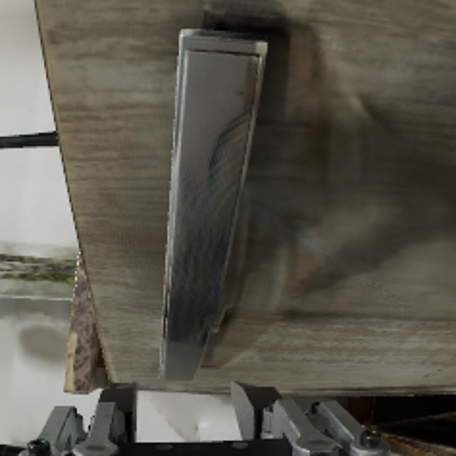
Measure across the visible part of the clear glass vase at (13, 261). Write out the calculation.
Real size ≈ 7.0 cm
Edges: (10, 295), (15, 240)
Size in the image = √((15 − 10)² + (295 − 240)²) = 55 px
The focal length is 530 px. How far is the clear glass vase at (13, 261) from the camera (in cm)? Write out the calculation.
Depth = focal length × real size / size in the image = 530 × 7.0 / 55 = 67.5 cm
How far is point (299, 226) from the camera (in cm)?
20.7
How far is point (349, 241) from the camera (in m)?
0.215
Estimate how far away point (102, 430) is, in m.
0.129
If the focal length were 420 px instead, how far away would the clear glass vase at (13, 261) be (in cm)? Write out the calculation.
Depth = focal length × real size / size in the image = 420 × 7.0 / 55 = 53.5 cm
